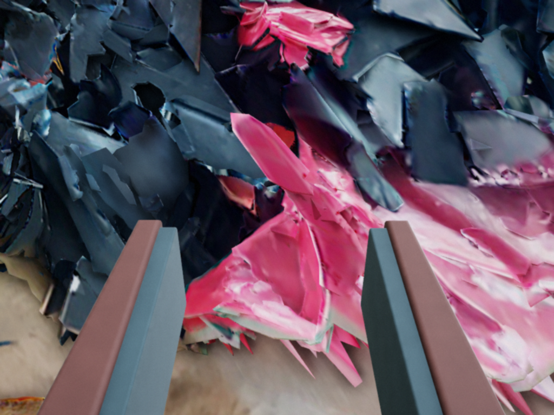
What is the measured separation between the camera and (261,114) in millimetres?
328

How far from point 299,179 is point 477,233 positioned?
10.6 cm

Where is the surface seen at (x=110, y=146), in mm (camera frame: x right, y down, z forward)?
(-110, -40, 346)

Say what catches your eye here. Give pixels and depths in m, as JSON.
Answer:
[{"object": "pale grey-blue scrap", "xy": [496, 67], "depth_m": 0.299}, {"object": "dark pointed shard", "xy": [191, 32], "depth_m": 0.338}]

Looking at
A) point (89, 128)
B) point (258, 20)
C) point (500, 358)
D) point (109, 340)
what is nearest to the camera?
point (109, 340)

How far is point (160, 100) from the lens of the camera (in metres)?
0.355

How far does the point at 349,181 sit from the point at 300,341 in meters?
0.097

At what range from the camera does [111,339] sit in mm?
72

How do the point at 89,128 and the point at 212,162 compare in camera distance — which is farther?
the point at 89,128

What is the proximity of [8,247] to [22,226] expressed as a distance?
17mm

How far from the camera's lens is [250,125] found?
0.268 meters

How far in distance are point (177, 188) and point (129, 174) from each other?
3.0cm

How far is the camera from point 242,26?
33.2 cm

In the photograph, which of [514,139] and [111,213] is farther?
[111,213]

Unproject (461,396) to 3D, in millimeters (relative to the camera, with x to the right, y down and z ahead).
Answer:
(23, 23, 64)

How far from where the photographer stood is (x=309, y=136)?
305 millimetres

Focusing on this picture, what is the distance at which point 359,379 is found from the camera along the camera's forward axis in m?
0.321

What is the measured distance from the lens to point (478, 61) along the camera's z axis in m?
0.299
